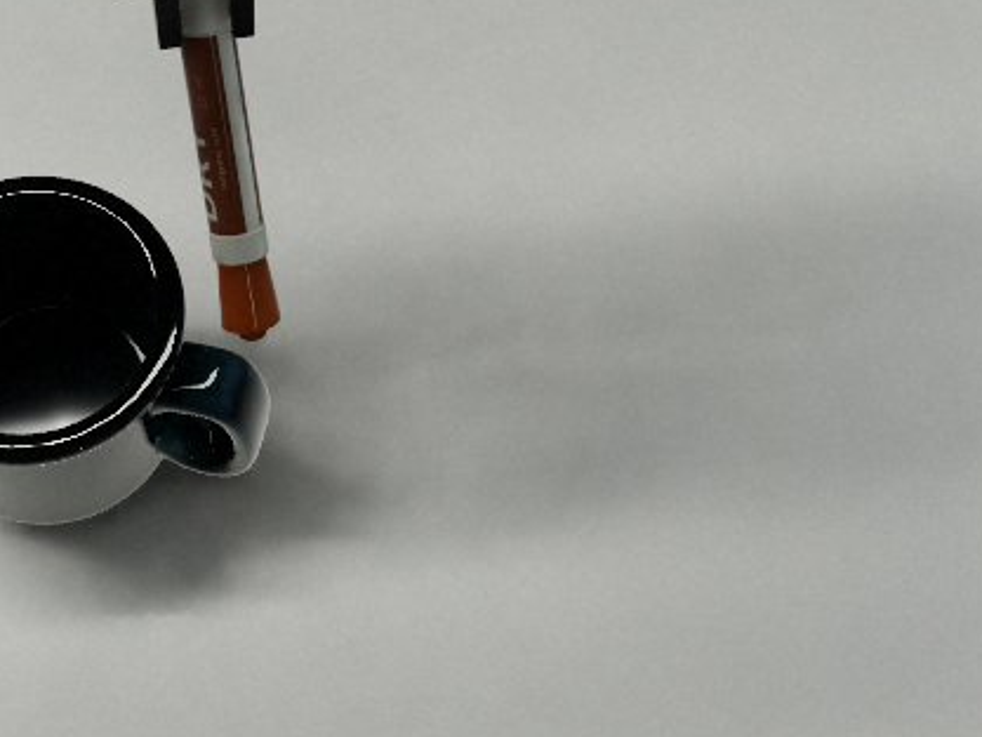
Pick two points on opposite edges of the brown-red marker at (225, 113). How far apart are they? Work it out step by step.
Real size ≈ 1.7 cm
Edge pixels: (191, 118), (247, 110)
Apparent size = √((247 - 191)² + (118 - 110)²) = 57 px
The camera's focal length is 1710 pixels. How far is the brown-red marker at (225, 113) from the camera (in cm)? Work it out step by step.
Distance from the camera = focal length × real size / apparent size = 1710 × 1.7 / 57 = 51.0 cm
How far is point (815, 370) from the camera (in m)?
0.69
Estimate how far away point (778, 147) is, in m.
0.74
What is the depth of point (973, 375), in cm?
69.4
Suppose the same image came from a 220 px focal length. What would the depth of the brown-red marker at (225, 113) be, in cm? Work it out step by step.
Distance from the camera = focal length × real size / apparent size = 220 × 1.7 / 57 = 6.6 cm
